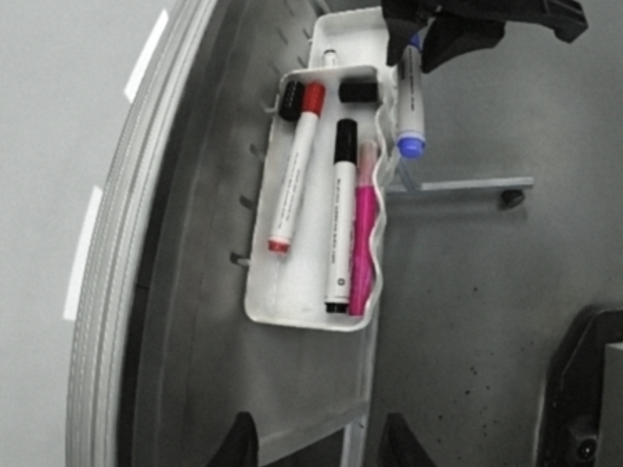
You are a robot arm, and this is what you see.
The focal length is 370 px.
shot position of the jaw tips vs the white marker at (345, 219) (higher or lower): Lower.
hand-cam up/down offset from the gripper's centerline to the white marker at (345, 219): 29 mm up.
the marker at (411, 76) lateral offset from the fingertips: 59 mm right.
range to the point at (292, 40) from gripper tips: 317 mm.
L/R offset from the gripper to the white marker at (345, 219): 18 mm right.
